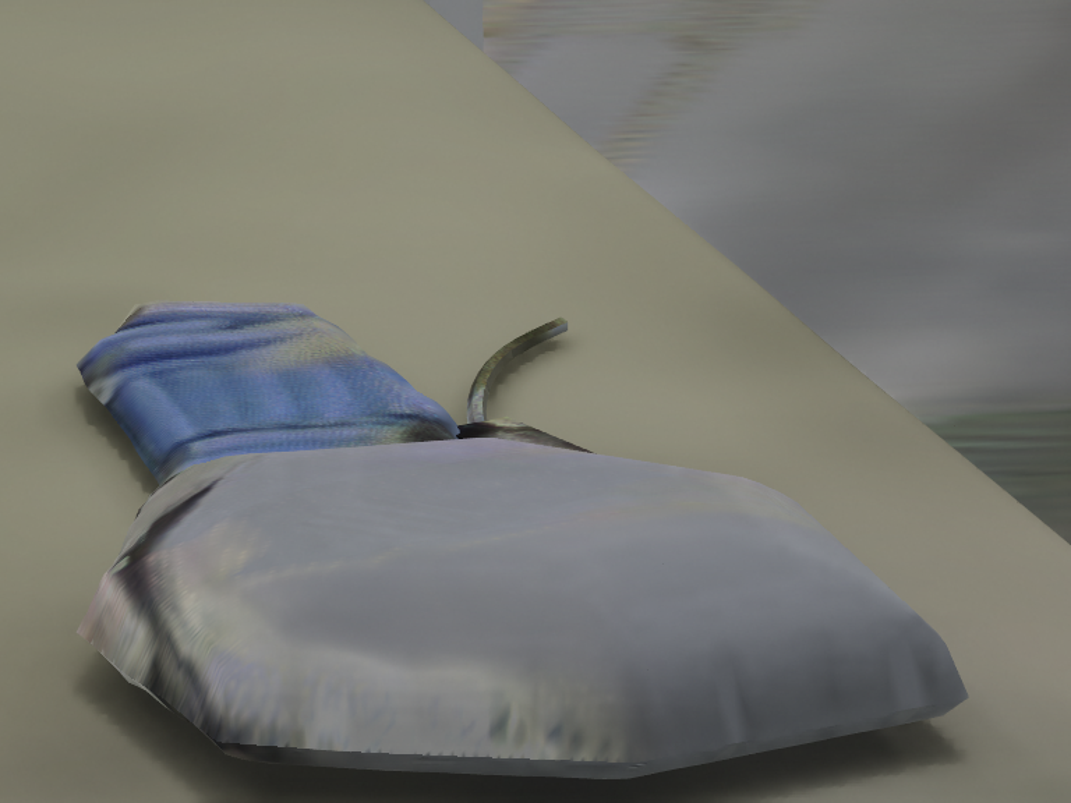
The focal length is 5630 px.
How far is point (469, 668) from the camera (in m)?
1.28
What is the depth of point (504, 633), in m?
1.28
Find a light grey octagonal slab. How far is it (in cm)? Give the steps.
Location: (580, 587)
Edge pixels: (96, 590), (928, 623)
Size in the image = sqrt((928 - 96)^2 + (623 - 590)^2) = 833 px
Physical size: about 19.8 cm
Distance from the camera = focal length * physical size / size in the image = 5630 * 19.8 / 833 = 133.8 cm
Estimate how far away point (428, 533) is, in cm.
132.8
